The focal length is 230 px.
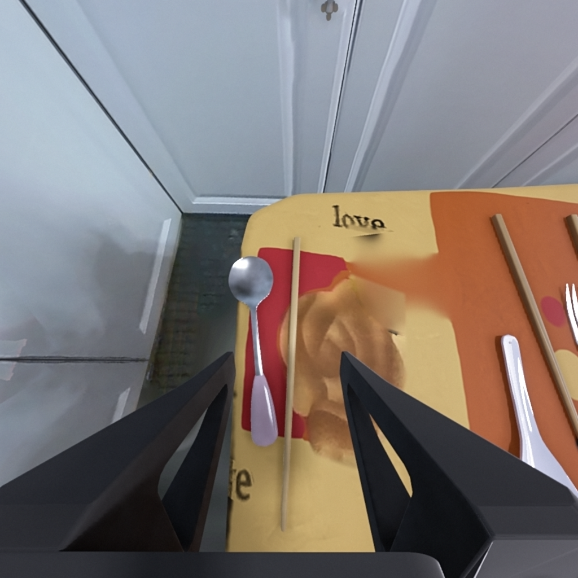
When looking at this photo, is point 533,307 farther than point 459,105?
No

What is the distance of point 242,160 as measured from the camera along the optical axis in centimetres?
54.6

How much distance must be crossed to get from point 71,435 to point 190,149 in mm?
627

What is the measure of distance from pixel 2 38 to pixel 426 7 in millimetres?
551

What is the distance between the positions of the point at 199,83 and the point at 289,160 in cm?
22.0

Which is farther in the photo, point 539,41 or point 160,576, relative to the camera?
point 539,41

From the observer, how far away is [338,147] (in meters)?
0.506

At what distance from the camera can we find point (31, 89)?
0.327 meters

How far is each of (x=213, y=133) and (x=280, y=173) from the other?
171 mm

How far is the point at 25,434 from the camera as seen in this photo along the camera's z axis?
35.2cm

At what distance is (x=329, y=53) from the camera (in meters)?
0.353

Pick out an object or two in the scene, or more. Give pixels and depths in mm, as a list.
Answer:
- wooden chopstick (501, 226): 225 mm
- white soup spoon (543, 457): 169 mm
- silver spoon (258, 274): 221 mm

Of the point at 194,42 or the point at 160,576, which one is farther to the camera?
the point at 194,42

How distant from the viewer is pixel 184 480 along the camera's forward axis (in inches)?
3.08

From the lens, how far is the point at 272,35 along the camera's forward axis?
0.335 m

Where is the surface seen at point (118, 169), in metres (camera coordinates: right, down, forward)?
(-0.362, -0.254, 0.486)

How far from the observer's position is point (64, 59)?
36.7cm

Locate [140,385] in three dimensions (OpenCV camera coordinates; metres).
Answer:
(-0.396, 0.258, 0.610)
